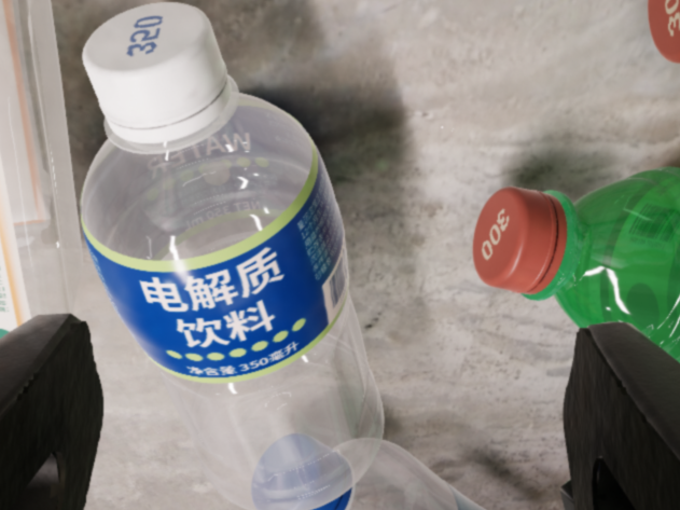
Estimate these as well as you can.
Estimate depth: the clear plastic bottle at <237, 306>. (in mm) 229
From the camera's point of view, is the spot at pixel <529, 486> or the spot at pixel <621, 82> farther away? spot at pixel <529, 486>
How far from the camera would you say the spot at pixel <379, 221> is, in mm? 306
